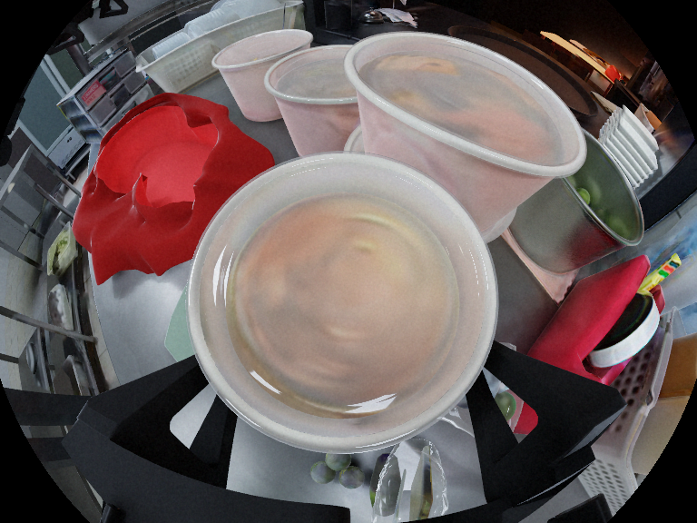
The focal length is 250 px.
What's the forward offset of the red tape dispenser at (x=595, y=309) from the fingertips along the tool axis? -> The red tape dispenser at (x=595, y=309) is 3.1 centimetres ahead.
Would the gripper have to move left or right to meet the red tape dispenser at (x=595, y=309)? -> Should be right.
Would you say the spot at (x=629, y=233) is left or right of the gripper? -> For the spot at (x=629, y=233), it's right.
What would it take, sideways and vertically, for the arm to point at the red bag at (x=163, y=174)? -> Move 26.9 centimetres left and 7.0 centimetres up.
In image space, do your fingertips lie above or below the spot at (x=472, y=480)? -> In the image, the fingertips are above the spot at (x=472, y=480).
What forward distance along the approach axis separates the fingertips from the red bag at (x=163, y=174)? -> About 22.9 centimetres, forward only.
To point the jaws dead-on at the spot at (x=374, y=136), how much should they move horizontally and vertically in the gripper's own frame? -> To center the spot at (x=374, y=136) on the tool axis, the gripper moves 1.1 centimetres right and 8.5 centimetres up.
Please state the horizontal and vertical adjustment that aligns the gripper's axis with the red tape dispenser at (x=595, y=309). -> The in-plane displacement from the gripper axis to the red tape dispenser at (x=595, y=309) amounts to 21.8 centimetres right and 2.2 centimetres down.
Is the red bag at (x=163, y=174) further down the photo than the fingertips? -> No.
